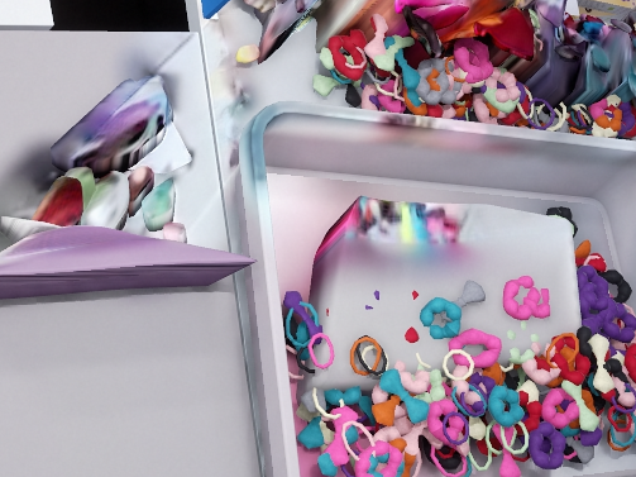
The extra depth of the point at (627, 27) over the purple wedge at (28, 258) is 0.4 meters.
The vector from the purple wedge at (28, 258) to the white paper at (161, 161) has a length of 0.2 meters.
Looking through the camera, the point at (350, 22) is about 1.9 meters away.
The distance from the camera to the white paper at (161, 161) is 1.8 meters.
